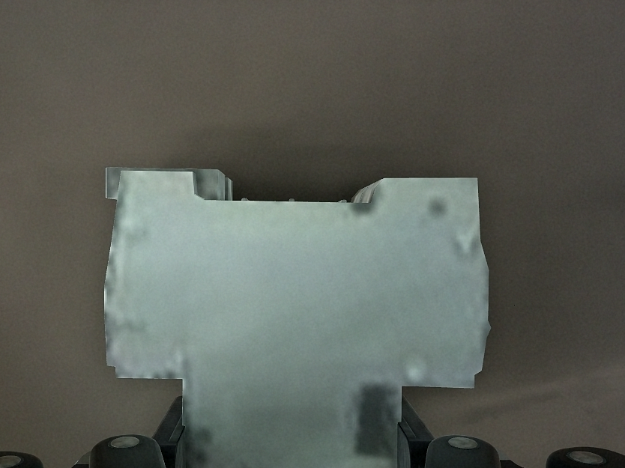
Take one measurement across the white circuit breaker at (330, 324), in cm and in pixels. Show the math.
Physical size ≈ 7.9 cm
Opposite edges: (104, 322), (490, 327)
Size in pixels = sqrt((490 - 104)^2 + (327 - 322)^2) = 386 px
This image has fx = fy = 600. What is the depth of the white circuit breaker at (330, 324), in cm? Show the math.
Distance = focal length * physical size / size in pixels = 600 * 7.9 / 386 = 12.3 cm
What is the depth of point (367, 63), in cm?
16.1
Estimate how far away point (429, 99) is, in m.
0.16
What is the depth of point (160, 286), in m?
0.12
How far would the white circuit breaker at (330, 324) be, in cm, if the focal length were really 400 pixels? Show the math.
Distance = focal length * physical size / size in pixels = 400 * 7.9 / 386 = 8.2 cm
